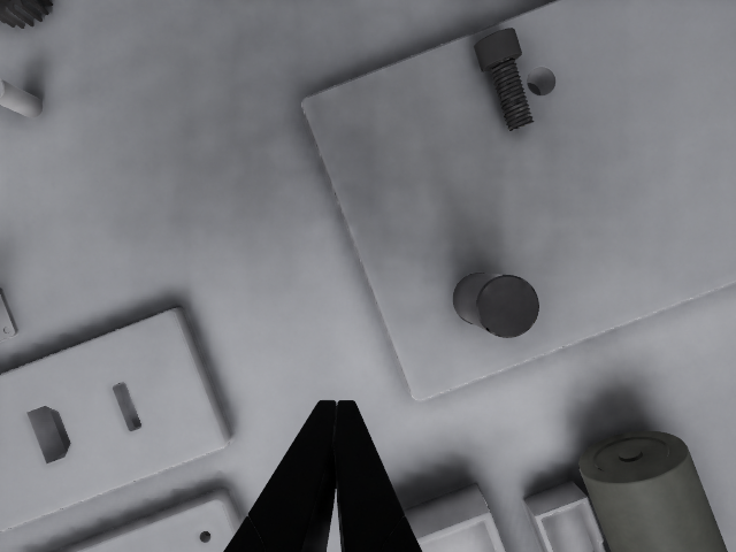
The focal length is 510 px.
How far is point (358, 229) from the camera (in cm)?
16.5
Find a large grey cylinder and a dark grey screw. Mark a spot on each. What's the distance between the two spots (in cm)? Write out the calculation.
Large grey cylinder: at (625, 468), depth ≈ 15.8 cm
Dark grey screw: at (503, 70), depth ≈ 15.5 cm
Gap across the image ≈ 12.8 cm
Depth gap = 15.8 - 15.5 = 0.3 cm
Distance = √(gap across the image² + depth gap²) = √(12.8² + 0.3²) = 12.8 cm
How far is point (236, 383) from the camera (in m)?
0.18
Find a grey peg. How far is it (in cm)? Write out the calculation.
Location: (491, 296)
Edges: (496, 275), (496, 335)
Span in the image = 335 - 275 = 60 px
Actual span ≈ 1.5 cm
Depth = focal length · actual span / span in the image = 510 · 1.5 / 60 = 12.8 cm
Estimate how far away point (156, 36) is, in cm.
17.8
